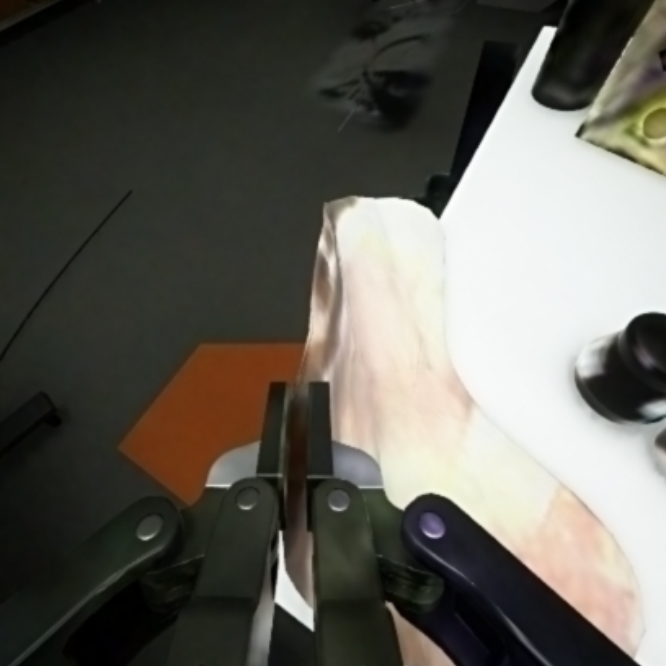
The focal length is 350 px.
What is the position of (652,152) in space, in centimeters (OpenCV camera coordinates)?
(33.1, -19.1, 37.9)

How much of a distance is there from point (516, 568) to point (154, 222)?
1464 mm

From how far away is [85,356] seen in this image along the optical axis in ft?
3.34

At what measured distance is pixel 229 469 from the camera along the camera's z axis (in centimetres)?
9.1

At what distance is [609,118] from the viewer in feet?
1.26

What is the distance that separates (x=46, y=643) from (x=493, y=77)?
0.86 metres

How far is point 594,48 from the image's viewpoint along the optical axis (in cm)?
38.1

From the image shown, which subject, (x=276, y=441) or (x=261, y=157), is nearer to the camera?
(x=276, y=441)

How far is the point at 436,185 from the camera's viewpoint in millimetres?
851

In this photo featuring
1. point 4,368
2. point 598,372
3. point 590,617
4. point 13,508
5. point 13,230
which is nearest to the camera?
point 590,617

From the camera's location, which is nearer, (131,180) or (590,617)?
(590,617)

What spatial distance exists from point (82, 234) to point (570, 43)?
4.851 feet

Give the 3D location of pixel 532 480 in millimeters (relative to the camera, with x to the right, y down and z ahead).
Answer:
(128, 95, 247)

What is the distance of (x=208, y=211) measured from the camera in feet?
4.22

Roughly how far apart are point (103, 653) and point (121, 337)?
114.8 cm

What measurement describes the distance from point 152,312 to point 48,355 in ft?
1.05

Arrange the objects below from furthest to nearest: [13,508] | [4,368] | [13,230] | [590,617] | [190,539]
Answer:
[13,230]
[4,368]
[13,508]
[590,617]
[190,539]

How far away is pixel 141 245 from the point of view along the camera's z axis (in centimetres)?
121.4

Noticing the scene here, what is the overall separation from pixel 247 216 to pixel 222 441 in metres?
0.80

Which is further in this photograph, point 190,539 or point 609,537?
point 609,537

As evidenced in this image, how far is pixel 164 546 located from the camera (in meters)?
0.07

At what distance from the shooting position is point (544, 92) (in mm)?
438

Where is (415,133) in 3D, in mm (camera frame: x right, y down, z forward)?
(339, -854, 1469)
